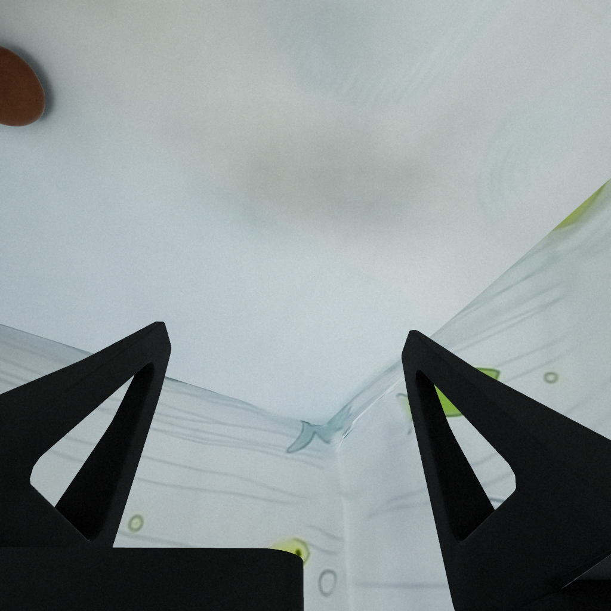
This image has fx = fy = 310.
From the tips of the fingers, how far forward along the approach axis is the point at (9, 85)? Tell me briefly.
Answer: Roughly 130 millimetres.
Estimate how far the point at (6, 68) sits to the left or right of the gripper tips. Tell me briefly.
Answer: Close to 159 millimetres left.
From this vantage point, how far off is the point at (19, 116)? Answer in a sentence.
Answer: I'd say 188 millimetres.
